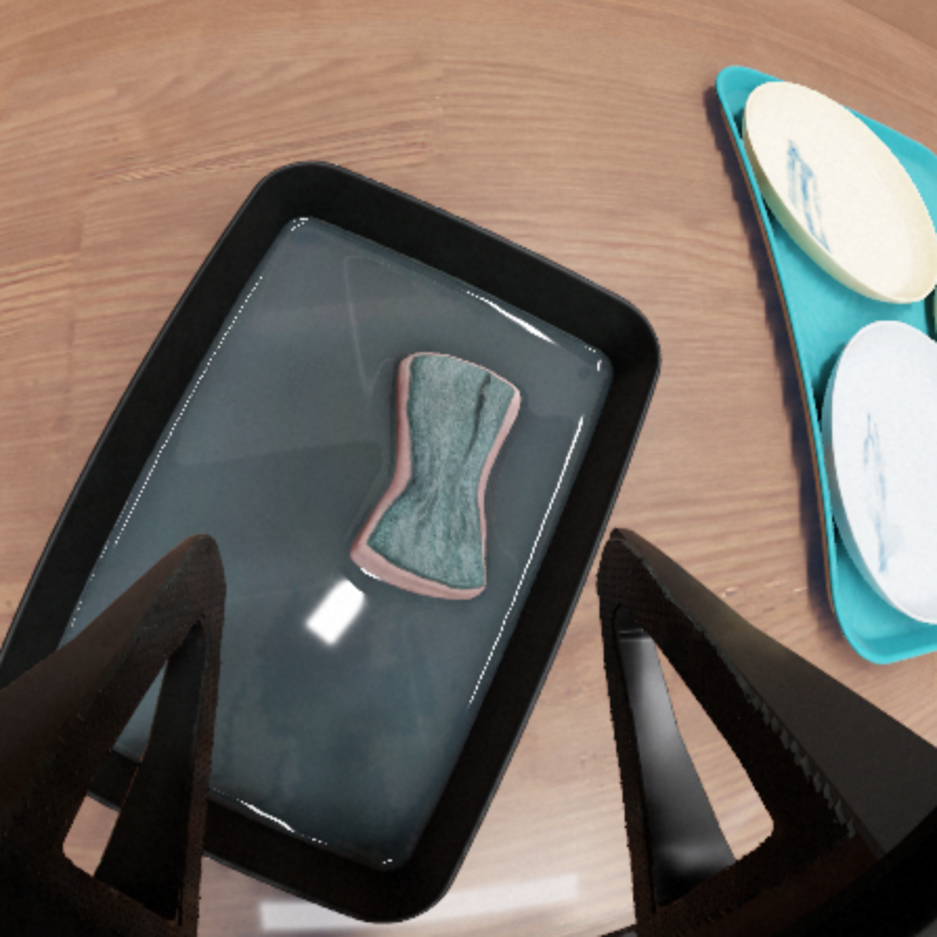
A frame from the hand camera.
What distance along the pointing axis separates the jaws from the sponge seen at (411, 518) (centimeters)? Leave out the unit. 10.0
Which is closest to the pincers, the white plate seen at (889, 395) or the pale yellow plate seen at (860, 214)? white plate
Are my finger tips less than 34 cm off from the spot at (470, 365)? (yes/no) yes
Hey, is the hand aimed at the sponge to within about 4 cm? (yes/no) no
